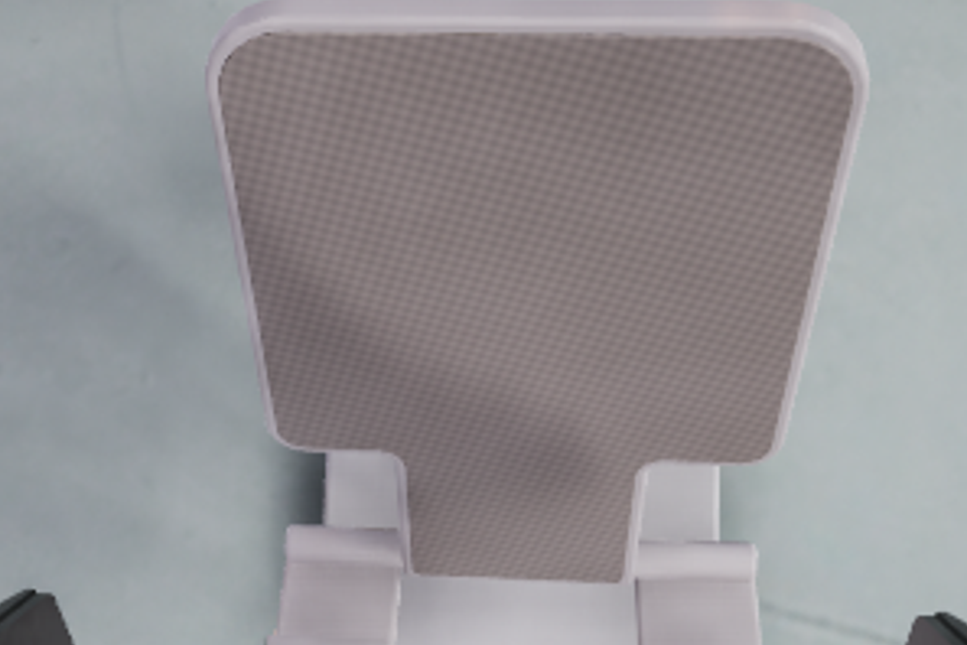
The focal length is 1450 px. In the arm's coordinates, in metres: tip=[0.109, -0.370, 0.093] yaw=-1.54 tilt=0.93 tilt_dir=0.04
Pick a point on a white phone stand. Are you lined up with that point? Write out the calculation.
White phone stand: at (503, 184)
Where the gripper would land if it went straight down: (484, 578)
Offset right in the picture ≈ 0.003 m
Offset up in the picture ≈ 0.041 m
Picture right, in the arm's axes = (cos(yaw), sin(yaw)) = (cos(-1.54), sin(-1.54)) = (0.031, -1.000)
Picture up, in the arm's axes = (-sin(yaw), cos(yaw)) = (1.000, 0.031)
Move = offset right · picture right + offset up · picture up = 0.003 · (0.031, -1.000) + 0.041 · (1.000, 0.031) = (0.041, -0.002) m
Target = tip + move = (0.109, -0.370) + (0.041, -0.002) = (0.150, -0.372) m
Distance to move = √(0.041² + (-0.002)²) = 0.041 m
Lined up (within 0.02 m)? 0.041 ≥ 0.02, so no
